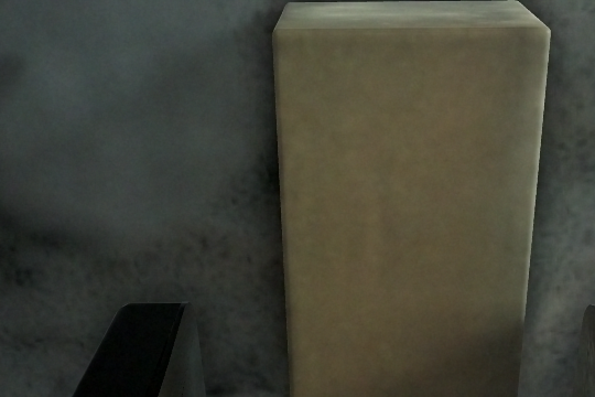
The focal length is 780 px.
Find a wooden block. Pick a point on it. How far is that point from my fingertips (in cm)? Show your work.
Where the fingertips would meet: at (384, 369), depth ~ 8.4 cm
Wooden block: at (453, 193), depth ~ 7.4 cm
Ahead = object depth - fingertip depth = 7.4 - 8.4 = -1.0 cm
Right of the fingertips ~ 0.6 cm
Down from the fingertips ~ -1.9 cm
Straight-line distance = sqrt(ahead**2 + right**2 + down**2) = sqrt((-1.0)**2 + 0.6**2 + (-1.9)**2) = 2.2 cm
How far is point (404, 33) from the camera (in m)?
0.068
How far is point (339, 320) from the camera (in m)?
0.079
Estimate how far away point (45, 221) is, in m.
0.092
